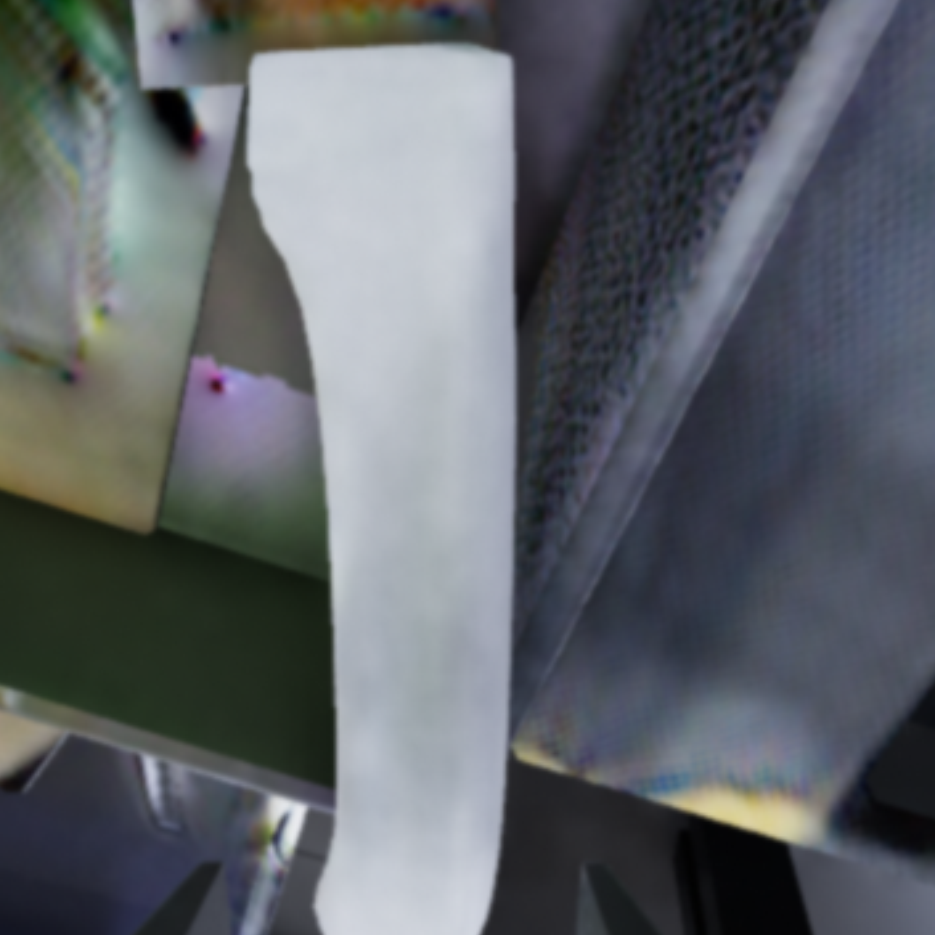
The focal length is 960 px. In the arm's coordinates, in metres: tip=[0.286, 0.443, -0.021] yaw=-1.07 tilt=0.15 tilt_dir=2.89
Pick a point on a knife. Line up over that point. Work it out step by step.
Knife: at (411, 332)
Spot straight below the gripper: (411, 843)
Offset right in the picture ≈ 0.000 m
Offset up in the picture ≈ 0.072 m
Picture right, in the arm's axes = (cos(yaw), sin(yaw)) = (cos(-1.07), sin(-1.07)) = (0.480, -0.877)
Picture up, in the arm's axes = (-sin(yaw), cos(yaw)) = (0.877, 0.480)
Move = offset right · picture right + offset up · picture up = 0.000 · (0.480, -0.877) + 0.072 · (0.877, 0.480) = (0.063, 0.035) m
Target = tip + move = (0.286, 0.443) + (0.063, 0.035) = (0.349, 0.478) m
Distance to move = √(0.063² + 0.035²) = 0.072 m
Lined up before the move (within 0.02 m)? 0.072 ≥ 0.02, so no
